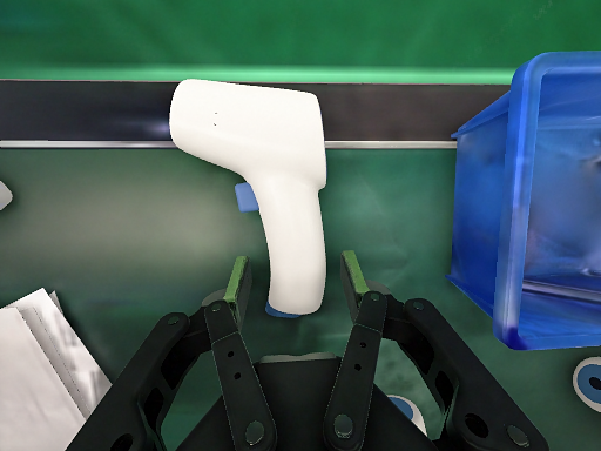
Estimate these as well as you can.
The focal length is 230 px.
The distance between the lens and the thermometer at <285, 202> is 13cm.
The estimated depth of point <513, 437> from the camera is 7cm.
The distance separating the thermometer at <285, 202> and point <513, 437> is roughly 12cm.
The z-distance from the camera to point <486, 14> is 18cm.
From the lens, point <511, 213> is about 11cm away.
